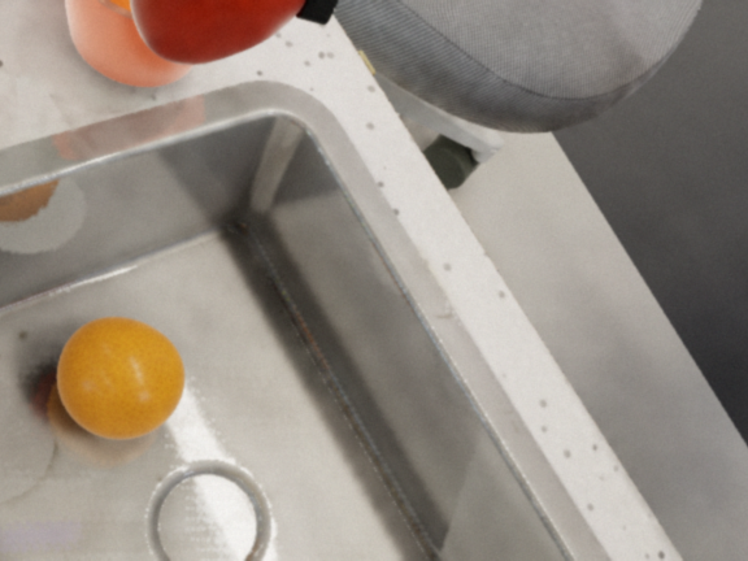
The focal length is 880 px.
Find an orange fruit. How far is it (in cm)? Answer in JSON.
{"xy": [137, 385], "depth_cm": 28.3}
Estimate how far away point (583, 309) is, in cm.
107.1
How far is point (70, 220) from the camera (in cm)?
29.7
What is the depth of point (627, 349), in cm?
106.9
